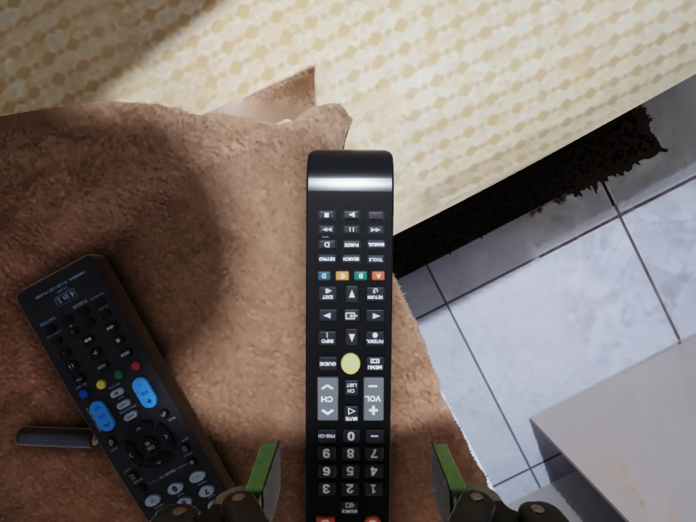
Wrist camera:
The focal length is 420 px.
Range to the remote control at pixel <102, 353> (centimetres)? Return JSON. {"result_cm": 22.8}
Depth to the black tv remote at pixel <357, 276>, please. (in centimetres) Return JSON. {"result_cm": 22.1}
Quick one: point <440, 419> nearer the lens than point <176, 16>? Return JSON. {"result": true}
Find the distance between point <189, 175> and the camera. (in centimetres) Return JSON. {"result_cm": 24.1}
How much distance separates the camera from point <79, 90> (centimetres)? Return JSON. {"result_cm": 30.7}
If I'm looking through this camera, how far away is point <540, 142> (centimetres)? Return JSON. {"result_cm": 33.5}
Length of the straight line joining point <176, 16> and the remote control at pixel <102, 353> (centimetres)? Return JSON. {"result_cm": 24.1}
